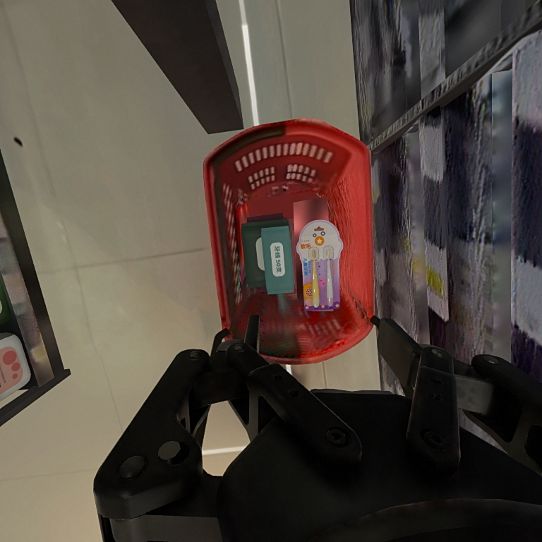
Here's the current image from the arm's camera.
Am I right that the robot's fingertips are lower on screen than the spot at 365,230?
Yes.
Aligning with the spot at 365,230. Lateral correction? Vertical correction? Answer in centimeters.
15.1 cm right, 2.6 cm up.
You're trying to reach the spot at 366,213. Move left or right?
Right.
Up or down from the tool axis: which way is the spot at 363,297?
Down.
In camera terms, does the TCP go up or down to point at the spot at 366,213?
Up.
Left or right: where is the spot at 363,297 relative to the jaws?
Right.
